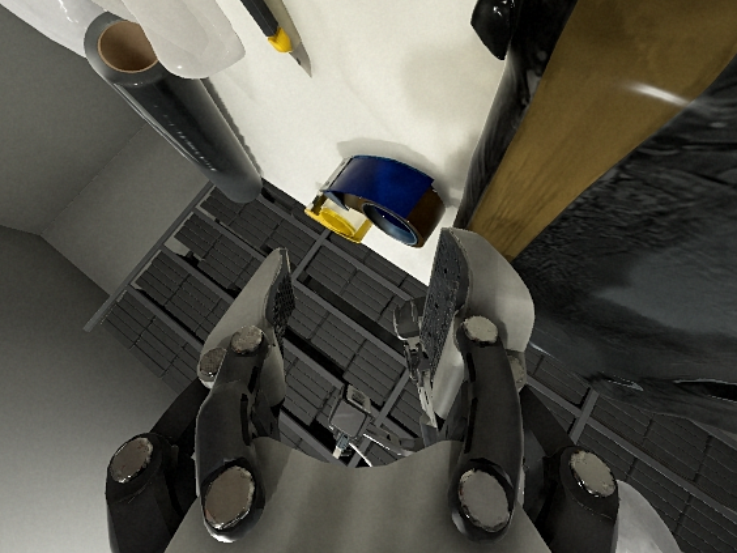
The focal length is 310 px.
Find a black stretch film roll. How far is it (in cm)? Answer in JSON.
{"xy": [105, 42], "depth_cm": 39.8}
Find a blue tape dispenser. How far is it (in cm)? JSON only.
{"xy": [408, 186], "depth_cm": 32.1}
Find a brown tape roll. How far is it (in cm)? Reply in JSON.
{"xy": [421, 220], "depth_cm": 32.3}
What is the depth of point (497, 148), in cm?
16.8
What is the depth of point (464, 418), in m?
0.064
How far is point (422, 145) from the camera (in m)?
0.288
